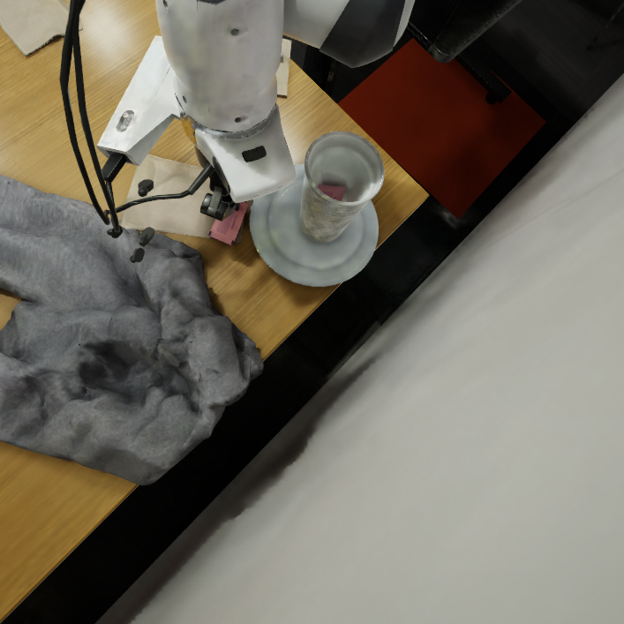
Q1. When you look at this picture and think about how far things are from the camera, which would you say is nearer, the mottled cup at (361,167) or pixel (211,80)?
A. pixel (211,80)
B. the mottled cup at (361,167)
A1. A. pixel (211,80)

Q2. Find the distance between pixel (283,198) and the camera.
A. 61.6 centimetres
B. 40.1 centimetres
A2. A. 61.6 centimetres

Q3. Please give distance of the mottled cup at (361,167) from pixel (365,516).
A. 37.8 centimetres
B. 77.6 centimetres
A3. A. 37.8 centimetres

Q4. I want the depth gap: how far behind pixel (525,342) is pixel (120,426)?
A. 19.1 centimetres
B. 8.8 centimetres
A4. B. 8.8 centimetres

